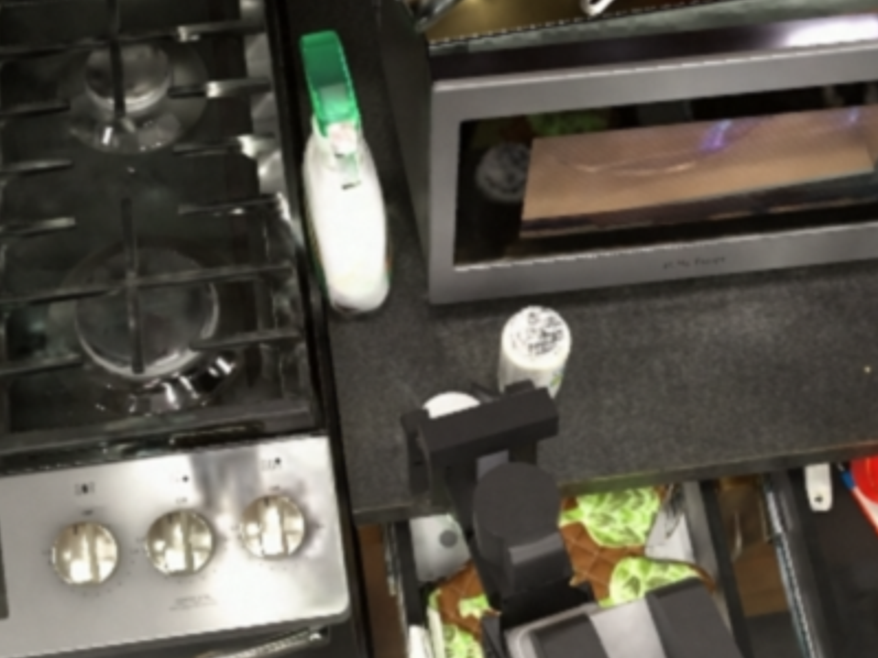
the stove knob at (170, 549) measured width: 0.052 m
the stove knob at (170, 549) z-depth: 0.949 m
